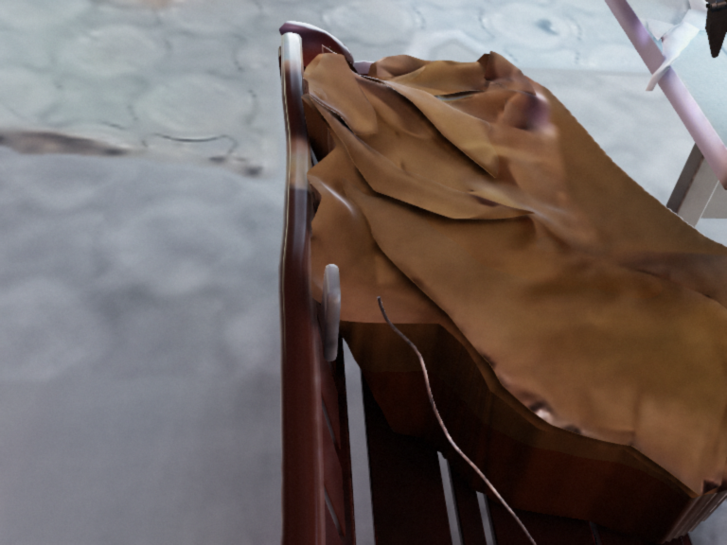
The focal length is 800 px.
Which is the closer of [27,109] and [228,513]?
[228,513]

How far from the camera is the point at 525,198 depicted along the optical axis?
1.117m

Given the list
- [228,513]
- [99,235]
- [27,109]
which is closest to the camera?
[228,513]

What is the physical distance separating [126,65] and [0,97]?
355mm

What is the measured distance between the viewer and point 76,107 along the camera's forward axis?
2.125 metres

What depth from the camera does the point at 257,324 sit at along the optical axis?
1641 millimetres

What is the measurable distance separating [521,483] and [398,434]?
189mm

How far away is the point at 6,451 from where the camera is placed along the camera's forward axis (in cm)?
138.1

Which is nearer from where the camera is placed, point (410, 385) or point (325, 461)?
point (325, 461)

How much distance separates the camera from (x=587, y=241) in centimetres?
107.3

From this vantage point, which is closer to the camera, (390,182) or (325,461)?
(325,461)

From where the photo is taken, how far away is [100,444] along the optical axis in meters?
1.409

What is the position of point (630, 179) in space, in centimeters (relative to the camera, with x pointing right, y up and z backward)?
(40.1, 14.0, -119.8)

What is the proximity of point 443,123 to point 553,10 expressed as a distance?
186.2 cm

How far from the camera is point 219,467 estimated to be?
1.397 m

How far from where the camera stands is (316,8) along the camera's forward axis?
264.5 centimetres

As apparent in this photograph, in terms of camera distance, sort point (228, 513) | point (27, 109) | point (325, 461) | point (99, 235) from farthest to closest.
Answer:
1. point (27, 109)
2. point (99, 235)
3. point (228, 513)
4. point (325, 461)

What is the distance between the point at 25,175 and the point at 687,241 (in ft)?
4.939

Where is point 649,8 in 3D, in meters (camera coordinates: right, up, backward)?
(0.443, 0.408, -1.237)

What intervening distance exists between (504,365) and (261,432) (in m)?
0.681

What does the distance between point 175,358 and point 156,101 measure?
90.6 centimetres

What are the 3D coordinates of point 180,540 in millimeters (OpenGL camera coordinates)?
(-297, -435, -1296)

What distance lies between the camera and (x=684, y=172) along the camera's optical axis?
132.5cm
